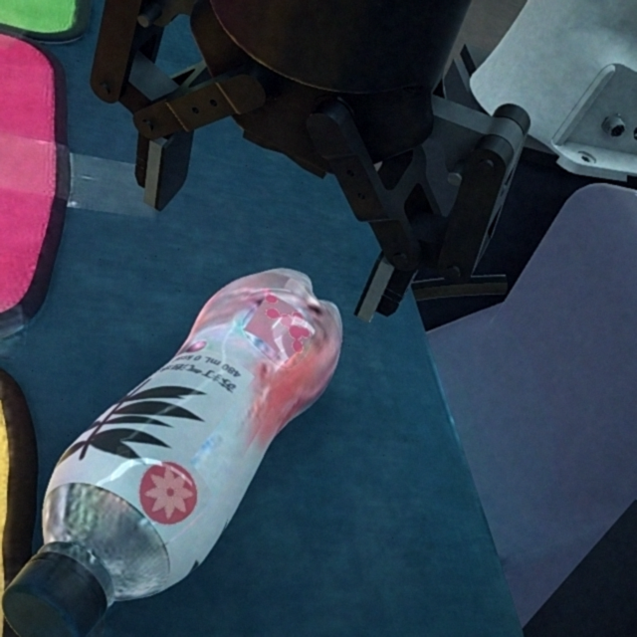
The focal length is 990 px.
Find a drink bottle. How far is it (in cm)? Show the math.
Position in the image: (270, 327)
Edge pixels: (138, 386), (251, 479)
Size in the image = √((251 - 138)² + (479 - 386)²) = 146 px
Actual size ≈ 5.8 cm
Depth = focal length × actual size / size in the image = 990 × 5.8 / 146 = 39.3 cm
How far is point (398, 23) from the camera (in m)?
0.253
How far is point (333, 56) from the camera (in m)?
0.260
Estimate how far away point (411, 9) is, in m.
0.251
